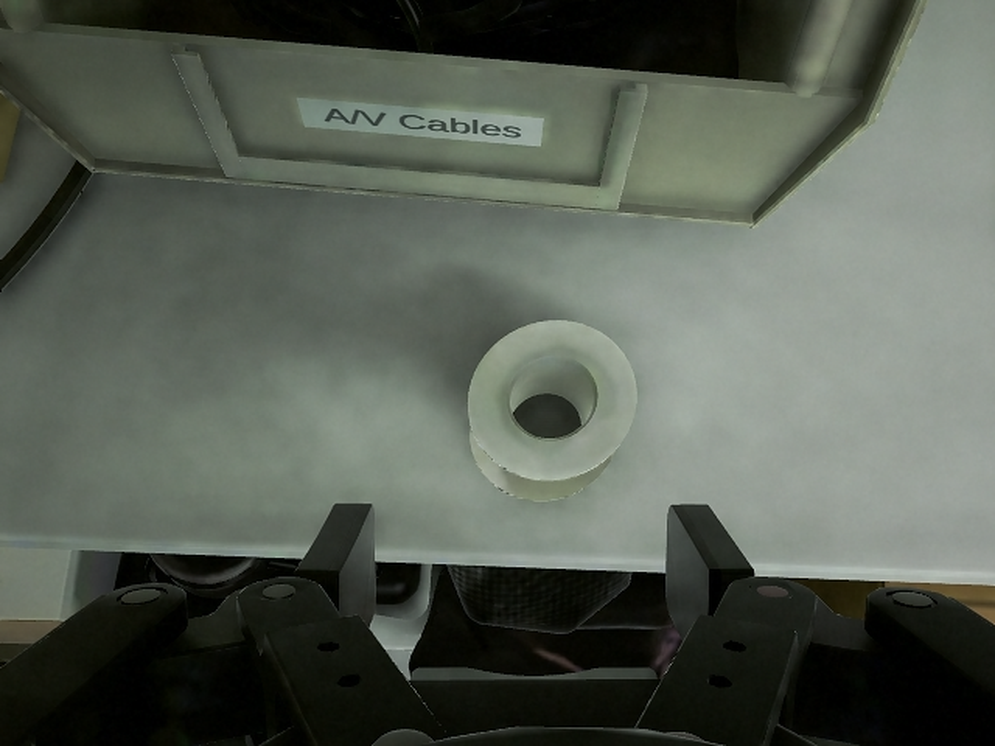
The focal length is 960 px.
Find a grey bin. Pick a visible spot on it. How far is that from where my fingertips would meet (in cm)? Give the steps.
Where the fingertips would meet: at (517, 538), depth ≈ 19.0 cm
Grey bin: at (319, 137), depth ≈ 24.3 cm
Ahead = object depth - fingertip depth = 24.3 - 19.0 = 5.3 cm
Right of the fingertips ≈ -4.9 cm
Down from the fingertips ≈ -9.3 cm
Straight-line distance = √(ahead² + right² + down²) = √(5.3² + (-4.9)² + (-9.3)²) = 11.8 cm
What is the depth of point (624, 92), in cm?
21.3
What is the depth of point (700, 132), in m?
0.23
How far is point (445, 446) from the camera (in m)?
0.28
